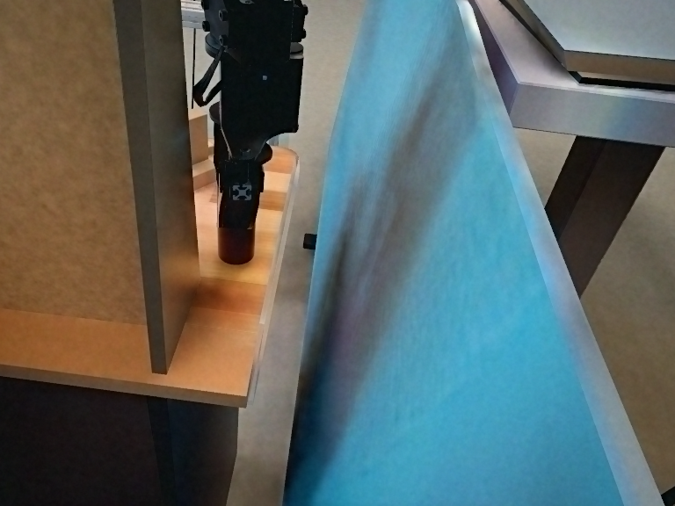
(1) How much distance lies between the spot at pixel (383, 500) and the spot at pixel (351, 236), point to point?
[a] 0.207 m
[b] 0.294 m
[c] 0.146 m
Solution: b
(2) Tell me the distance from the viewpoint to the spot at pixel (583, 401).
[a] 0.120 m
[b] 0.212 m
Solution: a
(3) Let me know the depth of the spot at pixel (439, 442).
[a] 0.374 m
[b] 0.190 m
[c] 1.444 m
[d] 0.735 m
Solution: b
